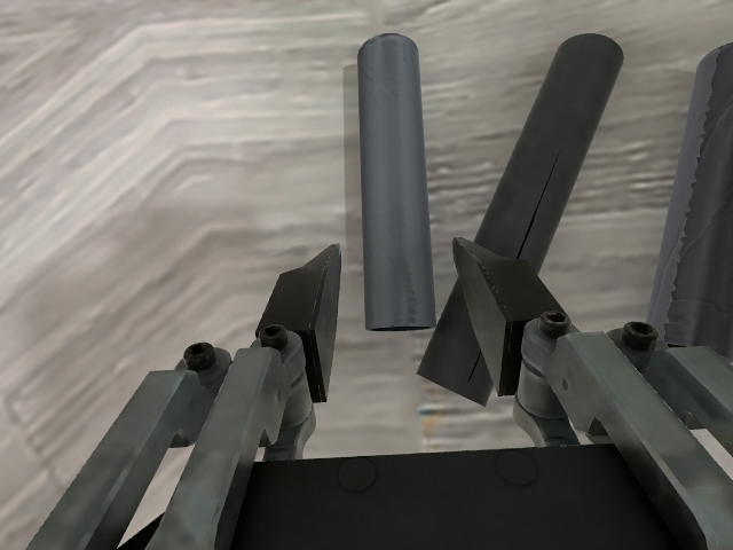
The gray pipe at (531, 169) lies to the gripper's right.
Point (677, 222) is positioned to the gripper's right.
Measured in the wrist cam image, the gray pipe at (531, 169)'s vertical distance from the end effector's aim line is 0.8 in up.
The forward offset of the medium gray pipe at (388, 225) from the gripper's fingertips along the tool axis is 0.7 in.
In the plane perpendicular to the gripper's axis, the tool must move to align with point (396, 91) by 0.1 in to the right and 1.8 in up.
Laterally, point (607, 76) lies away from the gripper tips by 3.4 in to the right.
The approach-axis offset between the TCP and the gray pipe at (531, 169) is 1.2 in.
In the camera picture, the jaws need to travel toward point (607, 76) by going up.
